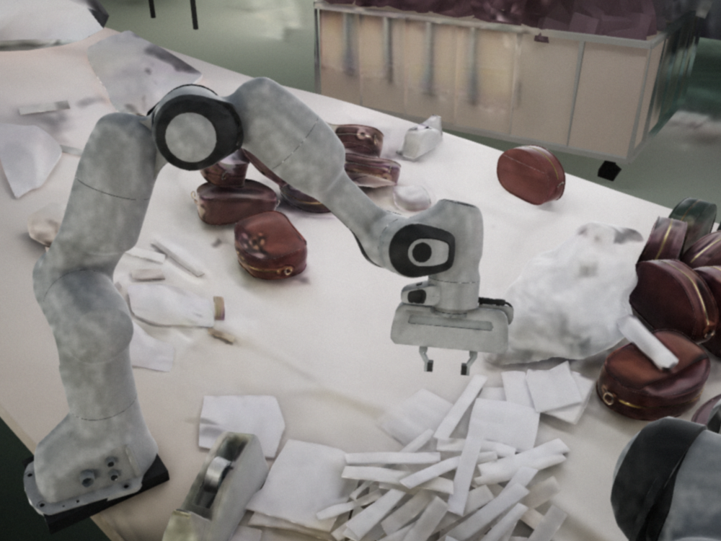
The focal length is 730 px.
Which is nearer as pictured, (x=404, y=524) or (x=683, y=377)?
(x=404, y=524)

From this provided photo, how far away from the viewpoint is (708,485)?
51.6cm

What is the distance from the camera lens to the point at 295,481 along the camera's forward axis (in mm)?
1255

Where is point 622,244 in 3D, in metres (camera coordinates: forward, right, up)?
(1.650, 0.591, 0.058)

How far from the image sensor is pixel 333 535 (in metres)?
1.164

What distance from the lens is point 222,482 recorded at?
45.95 inches

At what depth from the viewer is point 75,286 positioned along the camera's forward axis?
1.069m

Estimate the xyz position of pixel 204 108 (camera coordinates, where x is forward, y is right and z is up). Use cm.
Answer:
(97.6, -20.8, 21.6)

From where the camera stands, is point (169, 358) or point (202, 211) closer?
point (169, 358)

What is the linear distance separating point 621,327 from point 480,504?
553mm

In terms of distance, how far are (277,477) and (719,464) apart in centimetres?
87.1

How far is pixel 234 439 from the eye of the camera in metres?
1.235

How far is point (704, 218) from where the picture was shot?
187.1 centimetres

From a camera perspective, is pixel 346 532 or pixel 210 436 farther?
pixel 210 436

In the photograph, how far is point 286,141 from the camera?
3.451 ft

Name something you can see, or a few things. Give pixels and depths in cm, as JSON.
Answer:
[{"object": "brown pouch", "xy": [666, 387], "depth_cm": 139.9}, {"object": "white plastic bag", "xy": [591, 272], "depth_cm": 159.1}, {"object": "white strip", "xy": [470, 464], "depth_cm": 123.0}]

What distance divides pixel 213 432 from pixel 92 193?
543mm

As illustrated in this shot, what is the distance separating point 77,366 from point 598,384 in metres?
0.982
